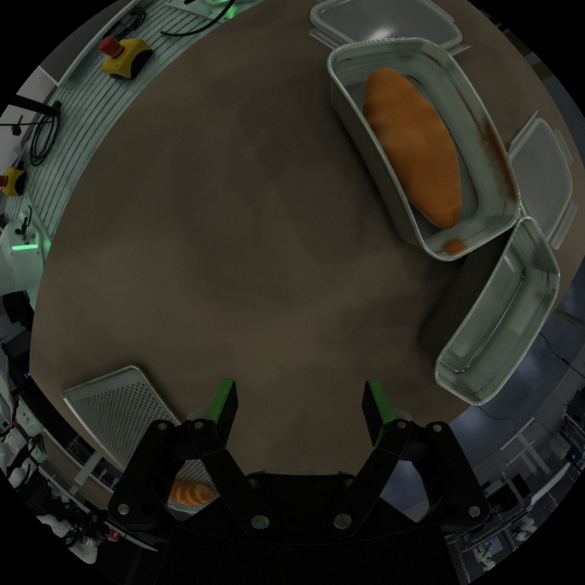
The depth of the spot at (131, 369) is 25 centimeters.
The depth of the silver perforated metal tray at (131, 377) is 25 centimeters.
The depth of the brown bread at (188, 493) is 29 centimeters.
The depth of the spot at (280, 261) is 21 centimeters.
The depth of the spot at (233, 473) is 7 centimeters.
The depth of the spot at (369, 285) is 21 centimeters.
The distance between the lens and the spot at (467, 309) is 16 centimeters.
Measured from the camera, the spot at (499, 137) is 11 centimeters away.
